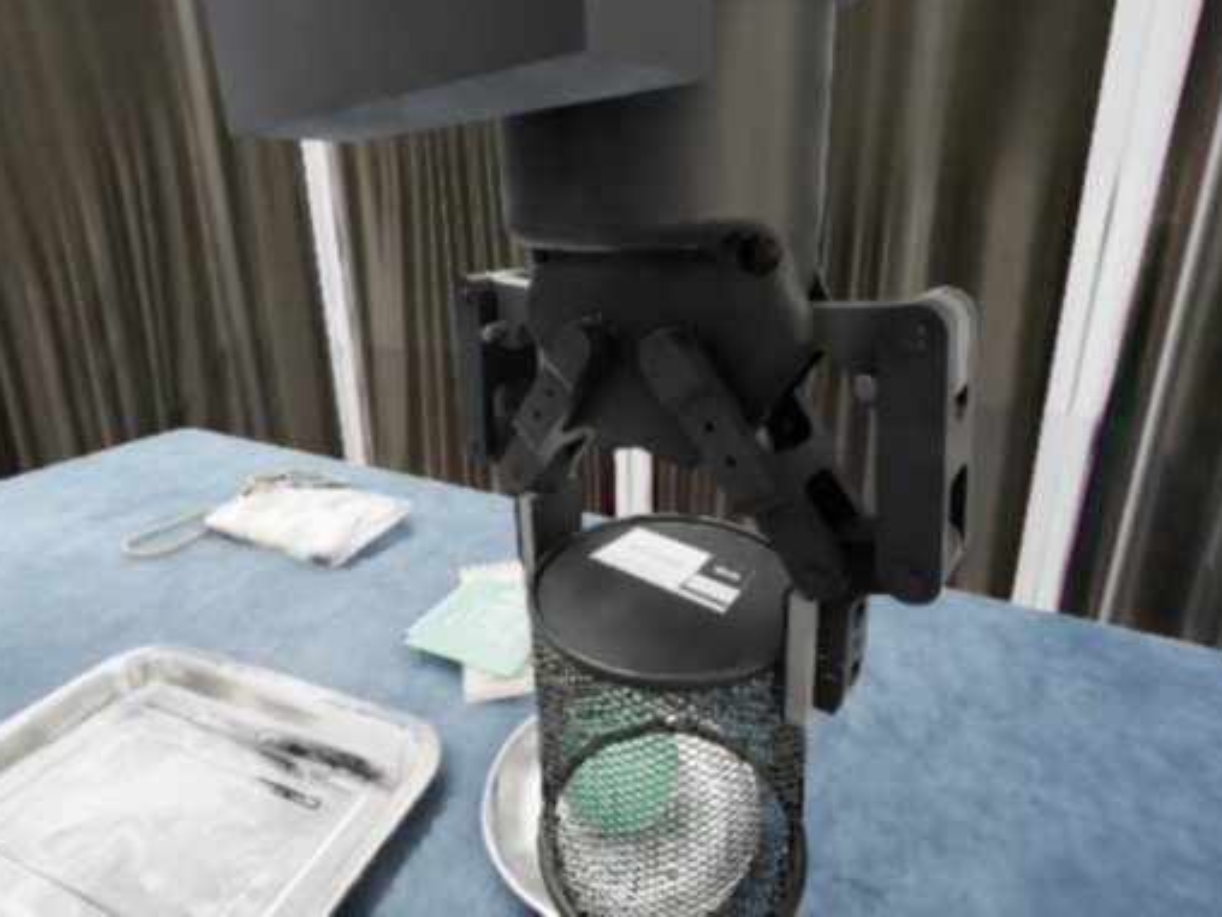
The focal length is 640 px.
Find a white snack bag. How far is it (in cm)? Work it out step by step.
Location: (275, 516)
Edge pixels: (300, 558), (312, 488)
Apparent span = √((312 - 300)² + (558 - 488)²) = 71 px
Actual span ≈ 6.9 cm
Distance = focal length × actual span / apparent span = 640 × 6.9 / 71 = 62.2 cm
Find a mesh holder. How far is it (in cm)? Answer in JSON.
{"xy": [629, 595], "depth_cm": 18.2}
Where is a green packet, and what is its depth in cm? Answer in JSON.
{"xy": [499, 619], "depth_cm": 44.7}
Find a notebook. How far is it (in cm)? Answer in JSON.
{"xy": [523, 682], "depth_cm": 40.4}
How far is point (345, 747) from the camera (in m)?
0.368
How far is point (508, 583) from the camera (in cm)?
49.6
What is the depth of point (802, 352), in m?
0.132
